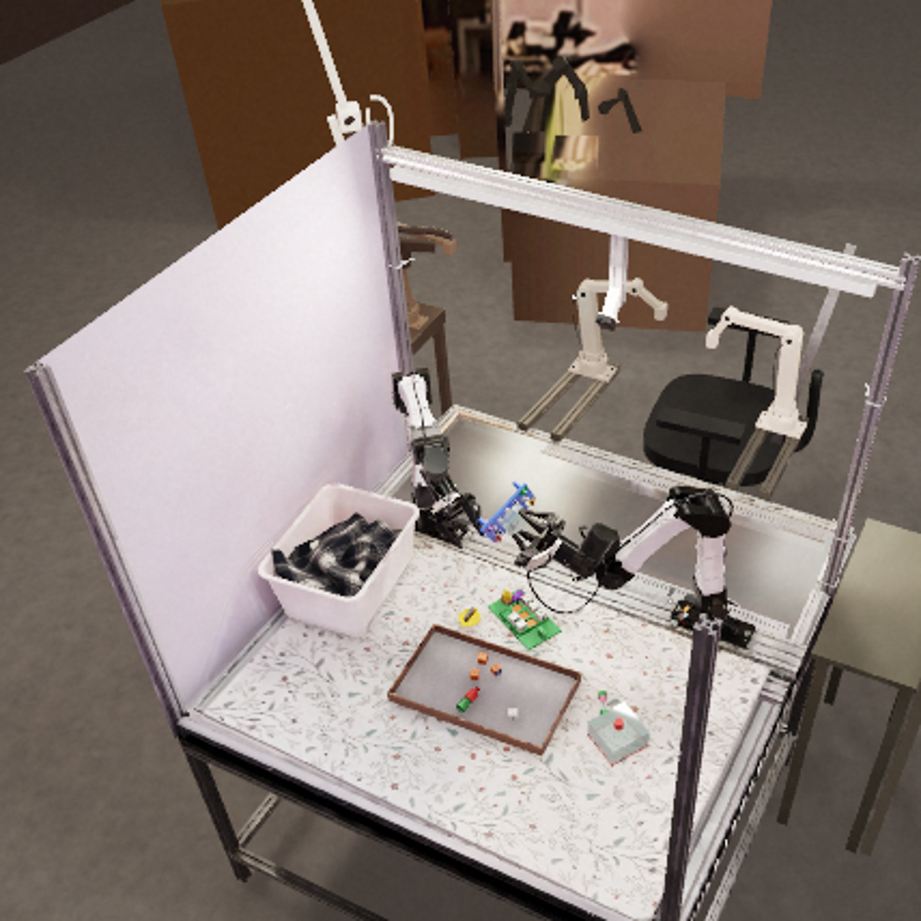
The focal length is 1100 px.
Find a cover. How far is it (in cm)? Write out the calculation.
Pixel: (618, 724)
Opposite edges: (596, 746), (641, 721)
Apparent size = sqrt((641 - 596)**2 + (746 - 721)**2) = 51 px
Physical size ~ 11.2 cm
Distance from the camera = focal length * physical size / apparent size = 1100 * 11.2 / 51 = 241.6 cm
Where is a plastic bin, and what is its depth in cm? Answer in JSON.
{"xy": [330, 511], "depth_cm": 283.0}
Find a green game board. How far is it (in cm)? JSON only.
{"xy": [547, 627], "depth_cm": 267.5}
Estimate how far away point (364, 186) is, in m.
2.540
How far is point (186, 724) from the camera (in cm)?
250.0
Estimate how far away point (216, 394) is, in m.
2.308
